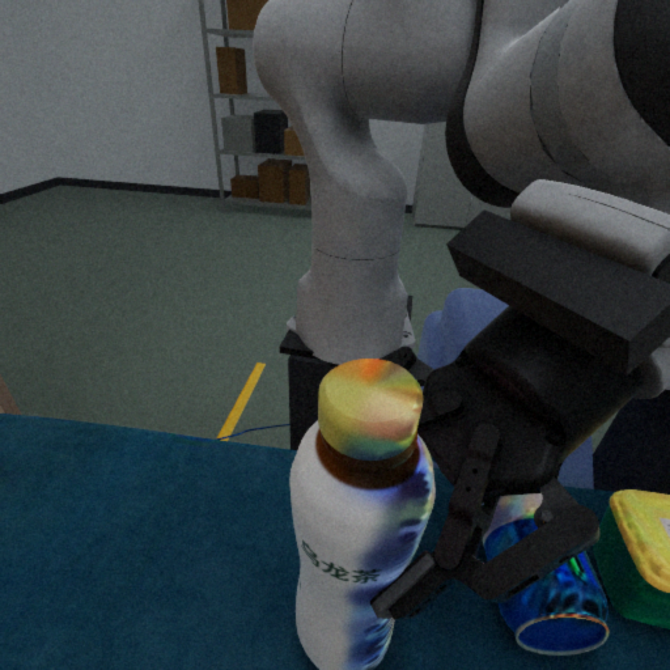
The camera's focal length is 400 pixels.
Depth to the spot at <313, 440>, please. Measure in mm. 174 millimeters
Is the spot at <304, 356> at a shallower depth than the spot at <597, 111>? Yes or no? no
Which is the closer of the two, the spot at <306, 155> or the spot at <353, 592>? the spot at <353, 592>
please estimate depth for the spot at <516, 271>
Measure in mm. 167 millimeters
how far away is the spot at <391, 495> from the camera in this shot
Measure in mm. 155 millimeters
